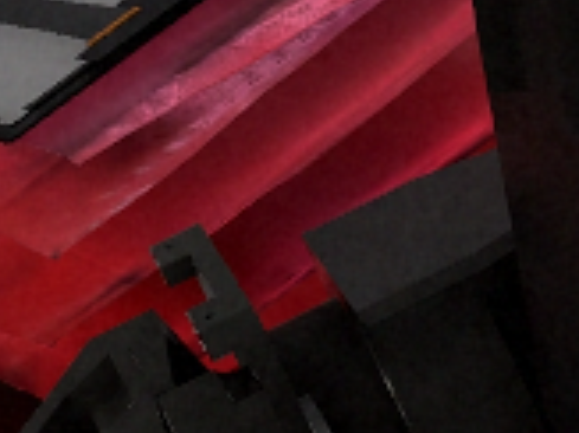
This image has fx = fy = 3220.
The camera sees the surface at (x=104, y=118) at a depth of 82.3 centimetres.
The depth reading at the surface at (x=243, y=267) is 84.1 centimetres.
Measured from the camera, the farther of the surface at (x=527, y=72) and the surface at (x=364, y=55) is the surface at (x=364, y=55).
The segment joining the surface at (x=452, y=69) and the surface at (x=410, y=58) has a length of 4.2 centimetres.
